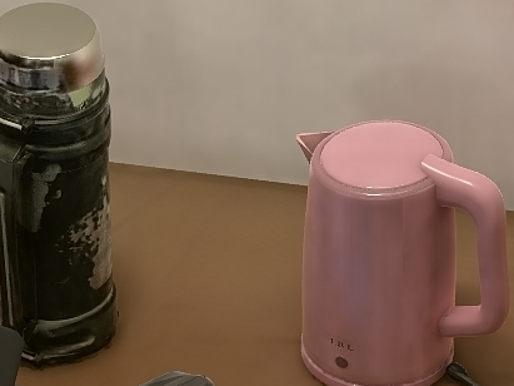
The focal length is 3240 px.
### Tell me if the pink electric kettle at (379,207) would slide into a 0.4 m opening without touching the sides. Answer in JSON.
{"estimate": true}

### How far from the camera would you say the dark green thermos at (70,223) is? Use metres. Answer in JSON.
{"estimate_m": 2.94}

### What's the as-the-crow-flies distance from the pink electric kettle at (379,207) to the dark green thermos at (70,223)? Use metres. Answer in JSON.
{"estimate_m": 0.29}

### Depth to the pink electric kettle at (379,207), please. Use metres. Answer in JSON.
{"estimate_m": 2.85}

